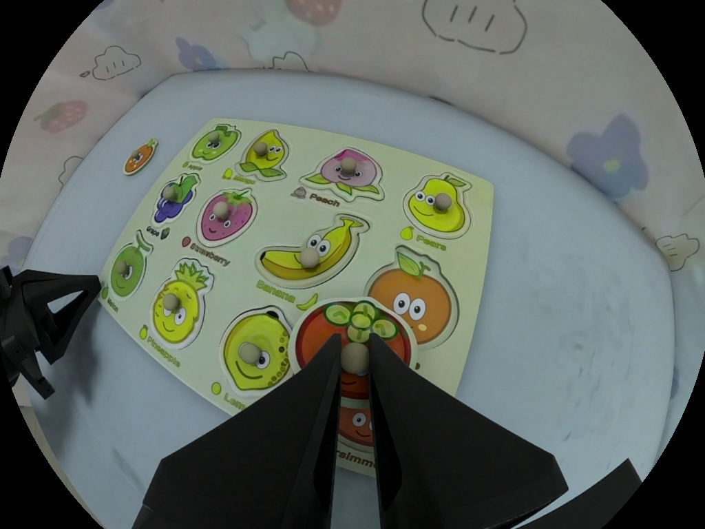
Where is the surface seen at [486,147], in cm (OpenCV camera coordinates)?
(13.3, -11.7, 20.6)

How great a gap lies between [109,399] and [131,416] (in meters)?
0.03

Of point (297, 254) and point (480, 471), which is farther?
point (297, 254)

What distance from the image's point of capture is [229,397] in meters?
0.12

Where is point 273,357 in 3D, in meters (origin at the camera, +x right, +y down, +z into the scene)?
(-0.044, 0.052, 0.129)

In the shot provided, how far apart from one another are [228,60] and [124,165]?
234 millimetres

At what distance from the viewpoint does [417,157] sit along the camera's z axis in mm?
185

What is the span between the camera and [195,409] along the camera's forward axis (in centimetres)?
12.0

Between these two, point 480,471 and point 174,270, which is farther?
point 174,270

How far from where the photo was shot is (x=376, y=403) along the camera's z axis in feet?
0.24

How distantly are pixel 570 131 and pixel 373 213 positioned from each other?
0.24m

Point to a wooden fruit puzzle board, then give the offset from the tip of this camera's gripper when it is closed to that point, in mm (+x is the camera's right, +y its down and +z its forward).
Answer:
[430,278], offset (48, -23, 57)

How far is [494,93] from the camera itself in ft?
0.61

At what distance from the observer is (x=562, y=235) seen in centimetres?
16.8

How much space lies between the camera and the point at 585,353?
12.8cm

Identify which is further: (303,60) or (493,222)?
(303,60)

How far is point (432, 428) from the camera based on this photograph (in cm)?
3.2

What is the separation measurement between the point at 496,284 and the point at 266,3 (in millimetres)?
359
